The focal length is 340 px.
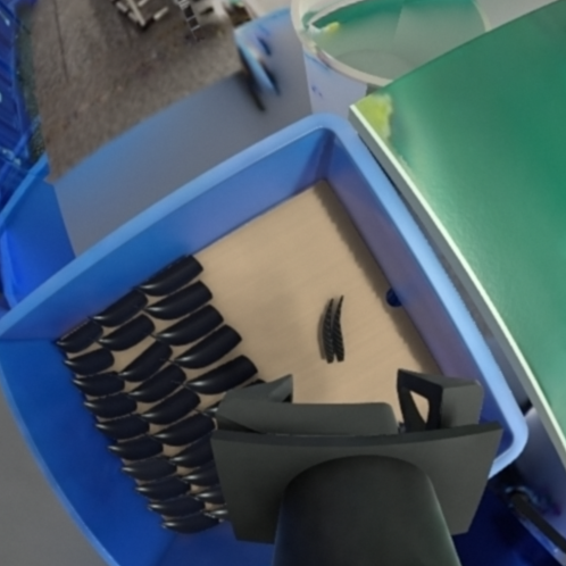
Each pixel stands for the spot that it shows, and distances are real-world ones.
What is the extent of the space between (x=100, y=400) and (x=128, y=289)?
189mm

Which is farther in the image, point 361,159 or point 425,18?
point 425,18

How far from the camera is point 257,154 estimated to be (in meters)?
0.305

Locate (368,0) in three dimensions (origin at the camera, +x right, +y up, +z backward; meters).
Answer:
(0.175, 0.622, -0.546)

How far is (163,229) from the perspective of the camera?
1.107ft

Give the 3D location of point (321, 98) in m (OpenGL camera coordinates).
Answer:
(0.068, 0.358, -0.587)

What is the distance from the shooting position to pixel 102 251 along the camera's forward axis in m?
0.322

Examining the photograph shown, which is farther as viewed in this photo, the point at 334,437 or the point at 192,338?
the point at 192,338

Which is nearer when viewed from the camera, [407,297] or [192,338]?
[407,297]

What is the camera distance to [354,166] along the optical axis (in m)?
0.302

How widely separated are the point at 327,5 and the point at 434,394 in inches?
29.30

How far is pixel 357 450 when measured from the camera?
0.103m

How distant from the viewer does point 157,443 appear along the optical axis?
45.2 cm

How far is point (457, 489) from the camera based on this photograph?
0.104m

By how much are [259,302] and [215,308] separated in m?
0.060

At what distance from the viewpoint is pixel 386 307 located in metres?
0.424

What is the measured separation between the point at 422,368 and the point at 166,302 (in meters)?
0.354
